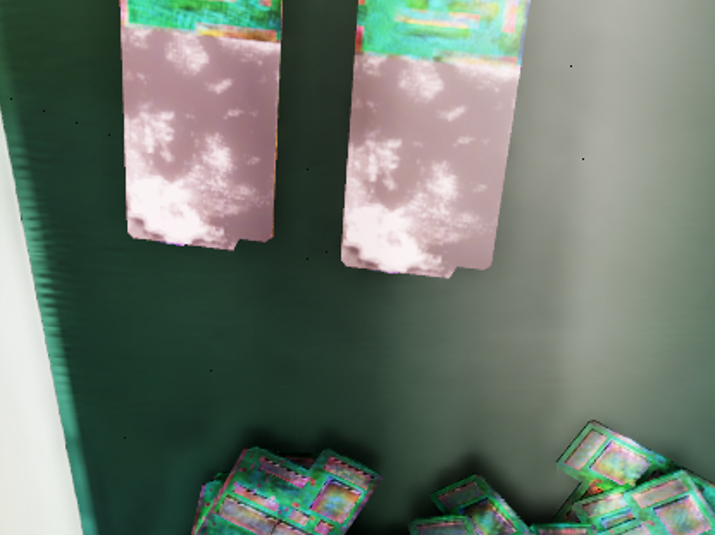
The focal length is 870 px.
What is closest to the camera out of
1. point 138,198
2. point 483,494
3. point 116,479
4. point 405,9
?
point 405,9

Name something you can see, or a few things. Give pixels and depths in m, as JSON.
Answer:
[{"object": "circuit board", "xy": [469, 9], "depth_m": 0.198}]

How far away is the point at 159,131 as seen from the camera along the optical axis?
0.221 metres

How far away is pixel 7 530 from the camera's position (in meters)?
0.292

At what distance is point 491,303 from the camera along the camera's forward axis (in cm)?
23.4

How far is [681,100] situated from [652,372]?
0.076 meters

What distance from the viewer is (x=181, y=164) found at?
0.224 meters

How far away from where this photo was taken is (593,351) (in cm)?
23.7

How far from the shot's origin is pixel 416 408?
0.252 m

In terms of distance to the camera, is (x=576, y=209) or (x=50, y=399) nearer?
(x=576, y=209)

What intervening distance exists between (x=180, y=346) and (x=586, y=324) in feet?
0.376

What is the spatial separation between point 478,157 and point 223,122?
64 mm

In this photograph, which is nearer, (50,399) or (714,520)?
(714,520)

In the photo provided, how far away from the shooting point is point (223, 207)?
228mm

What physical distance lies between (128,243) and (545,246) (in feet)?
0.370

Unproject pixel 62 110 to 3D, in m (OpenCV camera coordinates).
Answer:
(-0.076, -0.041, 0.226)

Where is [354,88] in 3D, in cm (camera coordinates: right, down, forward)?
(-0.1, -4.3, 21.0)

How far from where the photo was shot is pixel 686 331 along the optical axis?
0.230m
